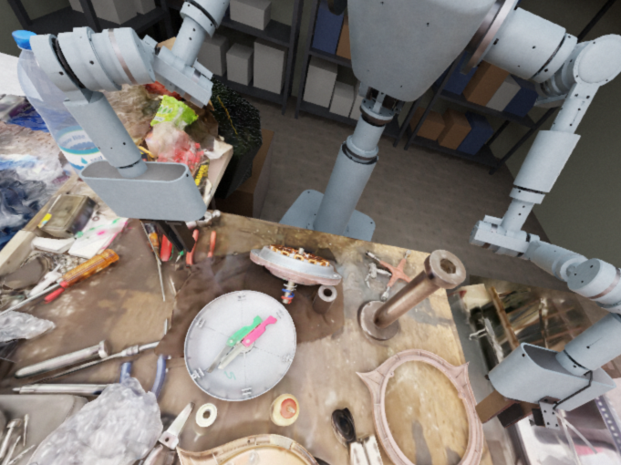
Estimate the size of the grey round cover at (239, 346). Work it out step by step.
True span ≈ 20.4 cm
Edges: (184, 346), (296, 346)
Apparent span = 296 − 184 = 112 px
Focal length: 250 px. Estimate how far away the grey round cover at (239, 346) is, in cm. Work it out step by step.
Depth = focal length × true span ÷ apparent span = 250 × 20.4 ÷ 112 = 45.5 cm
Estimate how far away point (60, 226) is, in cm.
50.3
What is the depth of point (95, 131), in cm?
31.0
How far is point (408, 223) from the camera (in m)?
2.15
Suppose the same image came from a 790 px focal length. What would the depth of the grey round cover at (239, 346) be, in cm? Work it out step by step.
Depth = focal length × true span ÷ apparent span = 790 × 20.4 ÷ 112 = 143.9 cm
